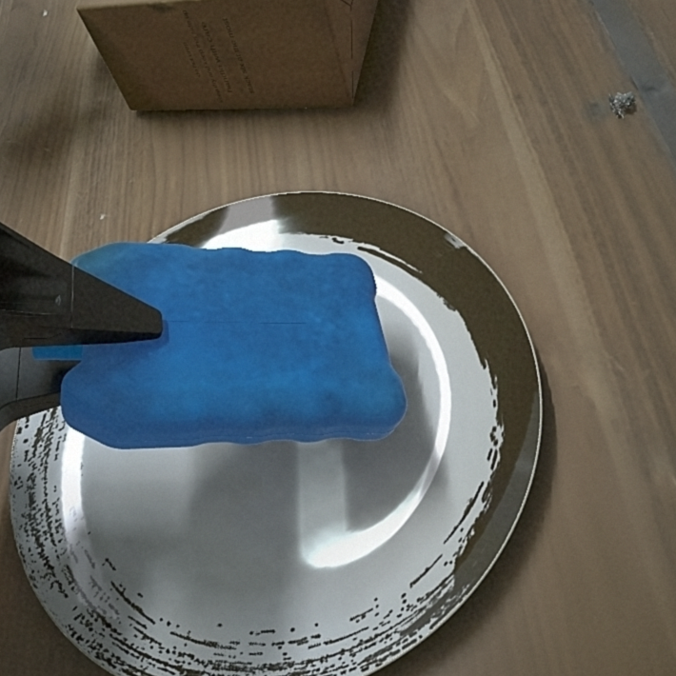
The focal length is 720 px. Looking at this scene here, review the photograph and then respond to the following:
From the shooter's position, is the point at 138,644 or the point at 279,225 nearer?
the point at 138,644

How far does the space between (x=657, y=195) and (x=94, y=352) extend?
11.39 inches

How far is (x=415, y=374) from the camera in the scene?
0.348 meters

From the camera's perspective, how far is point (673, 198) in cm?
37.2

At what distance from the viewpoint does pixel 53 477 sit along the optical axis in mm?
356

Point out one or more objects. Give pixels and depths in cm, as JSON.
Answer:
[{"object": "blue plastic freezer block", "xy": [237, 339], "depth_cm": 27.9}]

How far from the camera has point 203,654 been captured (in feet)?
0.976

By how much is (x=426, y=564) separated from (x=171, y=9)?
0.330 m

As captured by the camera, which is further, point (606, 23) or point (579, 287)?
point (606, 23)

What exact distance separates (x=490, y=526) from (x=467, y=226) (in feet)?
0.552

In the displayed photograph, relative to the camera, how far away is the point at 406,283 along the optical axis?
373 mm

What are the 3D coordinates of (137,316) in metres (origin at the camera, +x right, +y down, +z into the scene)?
(-0.074, -0.008, 0.264)

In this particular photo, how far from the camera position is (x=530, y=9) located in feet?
1.530

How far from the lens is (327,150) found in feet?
1.450

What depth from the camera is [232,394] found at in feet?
0.867

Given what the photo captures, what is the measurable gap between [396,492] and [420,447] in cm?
2.3

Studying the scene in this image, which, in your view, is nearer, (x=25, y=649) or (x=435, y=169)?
(x=25, y=649)

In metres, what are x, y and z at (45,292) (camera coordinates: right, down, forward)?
(-0.102, -0.016, 0.248)
